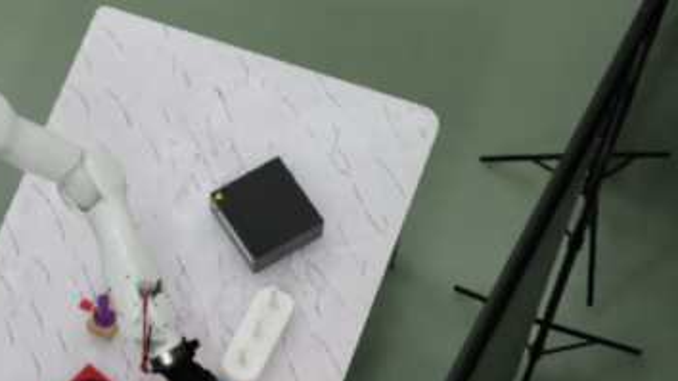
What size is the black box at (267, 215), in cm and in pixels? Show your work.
True span: about 19.3 cm
Edge pixels: (241, 176), (291, 252)
Span in the image = sqrt((291 - 241)^2 + (252 - 176)^2) = 91 px
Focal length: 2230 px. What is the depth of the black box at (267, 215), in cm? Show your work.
Distance from the camera = focal length * true span / span in the image = 2230 * 19.3 / 91 = 473.0 cm
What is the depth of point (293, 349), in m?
4.647
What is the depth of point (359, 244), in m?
4.741
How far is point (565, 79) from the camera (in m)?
5.710
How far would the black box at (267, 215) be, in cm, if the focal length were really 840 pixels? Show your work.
Distance from the camera = focal length * true span / span in the image = 840 * 19.3 / 91 = 178.2 cm
